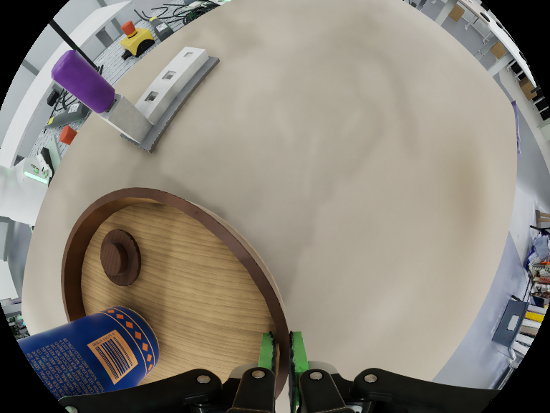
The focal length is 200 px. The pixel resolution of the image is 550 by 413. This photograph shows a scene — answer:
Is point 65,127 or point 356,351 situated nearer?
point 356,351

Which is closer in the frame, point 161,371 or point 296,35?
point 161,371

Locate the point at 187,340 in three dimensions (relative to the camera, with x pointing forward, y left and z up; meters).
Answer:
(0.100, 0.056, -0.086)

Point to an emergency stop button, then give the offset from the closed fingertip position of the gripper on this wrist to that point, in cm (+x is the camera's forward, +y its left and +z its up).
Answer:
[140, 38], offset (20.9, 35.5, 51.5)

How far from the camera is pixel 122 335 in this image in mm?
72

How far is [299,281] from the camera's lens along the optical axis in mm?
154

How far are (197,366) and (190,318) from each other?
0.125ft

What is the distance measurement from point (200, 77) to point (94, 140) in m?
0.163

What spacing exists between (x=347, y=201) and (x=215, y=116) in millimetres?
145

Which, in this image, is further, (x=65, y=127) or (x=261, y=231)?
(x=65, y=127)

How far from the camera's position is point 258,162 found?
167mm

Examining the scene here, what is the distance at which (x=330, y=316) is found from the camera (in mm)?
150

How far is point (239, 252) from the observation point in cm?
8.9

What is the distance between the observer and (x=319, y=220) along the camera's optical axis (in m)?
0.161

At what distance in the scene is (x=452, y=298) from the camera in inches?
5.81

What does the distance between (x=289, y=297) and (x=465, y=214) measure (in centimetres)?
22.2

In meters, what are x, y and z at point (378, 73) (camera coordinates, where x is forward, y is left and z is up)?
(0.184, -0.126, 0.161)

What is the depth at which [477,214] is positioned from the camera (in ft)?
0.526
